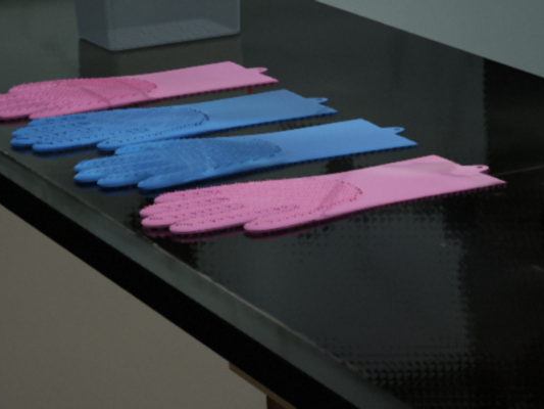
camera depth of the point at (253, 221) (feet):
7.3
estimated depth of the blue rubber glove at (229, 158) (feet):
8.0
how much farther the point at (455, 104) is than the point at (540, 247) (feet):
1.7
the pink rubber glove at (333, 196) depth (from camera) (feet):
7.5
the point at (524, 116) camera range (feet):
8.5
